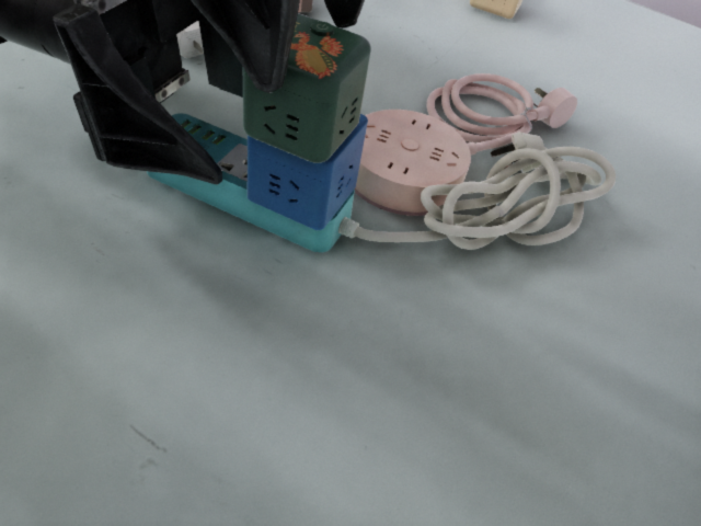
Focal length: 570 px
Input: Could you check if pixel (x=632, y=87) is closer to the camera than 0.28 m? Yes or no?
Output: no
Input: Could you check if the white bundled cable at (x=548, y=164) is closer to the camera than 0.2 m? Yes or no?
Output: no
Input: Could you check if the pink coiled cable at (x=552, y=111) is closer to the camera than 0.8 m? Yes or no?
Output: yes
